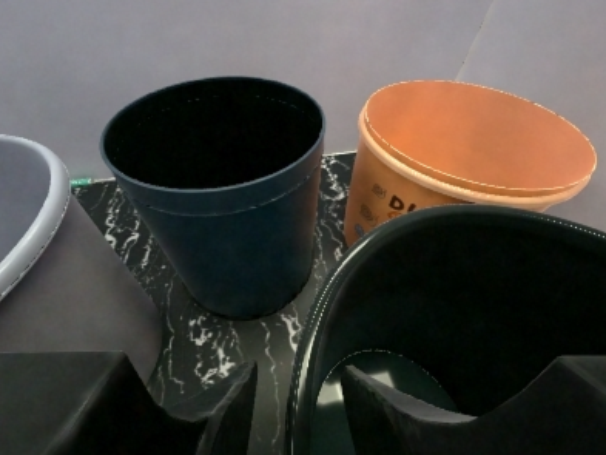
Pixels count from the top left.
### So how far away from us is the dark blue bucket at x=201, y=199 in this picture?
18.1cm

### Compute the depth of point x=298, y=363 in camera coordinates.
10.9cm

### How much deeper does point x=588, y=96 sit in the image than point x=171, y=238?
12.7cm

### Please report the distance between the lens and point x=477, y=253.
20.0cm

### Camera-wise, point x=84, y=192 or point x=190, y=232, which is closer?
point x=190, y=232

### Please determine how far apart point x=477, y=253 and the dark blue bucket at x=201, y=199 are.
21.3cm

